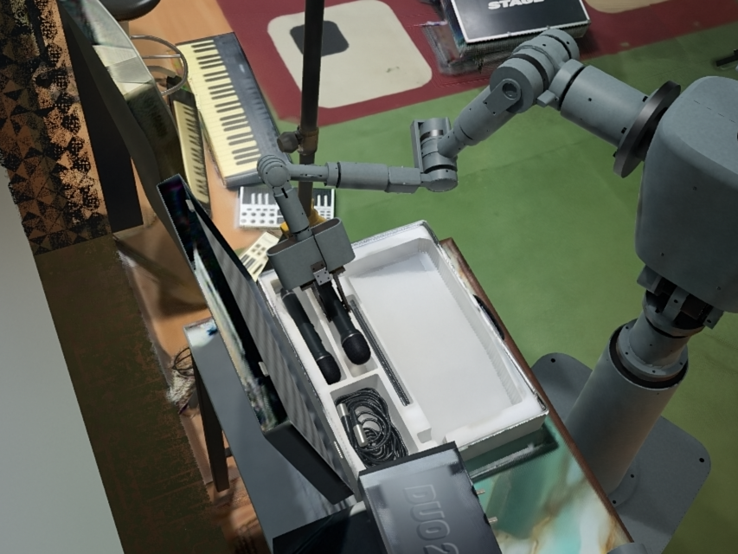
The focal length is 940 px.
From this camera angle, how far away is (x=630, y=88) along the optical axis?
148.7 cm

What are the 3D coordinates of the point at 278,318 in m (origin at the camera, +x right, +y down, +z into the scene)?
(-0.183, 0.083, 1.884)

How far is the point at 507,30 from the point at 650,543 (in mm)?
1995

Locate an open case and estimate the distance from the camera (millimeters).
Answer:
[235, 317], 1436 millimeters

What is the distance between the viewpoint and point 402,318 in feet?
6.448

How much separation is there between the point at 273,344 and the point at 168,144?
0.767 metres

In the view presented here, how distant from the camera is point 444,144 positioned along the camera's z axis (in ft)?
6.089

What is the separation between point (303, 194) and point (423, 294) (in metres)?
0.460

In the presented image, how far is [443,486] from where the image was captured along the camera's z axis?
1626 mm

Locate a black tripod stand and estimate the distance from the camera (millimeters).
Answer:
(310, 99), 2038 millimeters

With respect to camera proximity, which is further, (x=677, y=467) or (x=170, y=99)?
(x=170, y=99)

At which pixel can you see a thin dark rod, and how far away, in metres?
[357,311], 1.926 metres

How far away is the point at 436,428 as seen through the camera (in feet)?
5.964

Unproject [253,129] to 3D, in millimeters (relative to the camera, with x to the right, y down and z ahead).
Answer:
(-405, -519, 3293)

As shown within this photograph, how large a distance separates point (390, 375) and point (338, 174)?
406 millimetres

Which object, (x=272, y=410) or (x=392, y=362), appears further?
(x=392, y=362)

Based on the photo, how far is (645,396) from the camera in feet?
6.080

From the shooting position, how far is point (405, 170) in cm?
185.1

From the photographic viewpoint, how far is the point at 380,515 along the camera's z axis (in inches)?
62.54

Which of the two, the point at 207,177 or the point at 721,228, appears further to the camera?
the point at 207,177
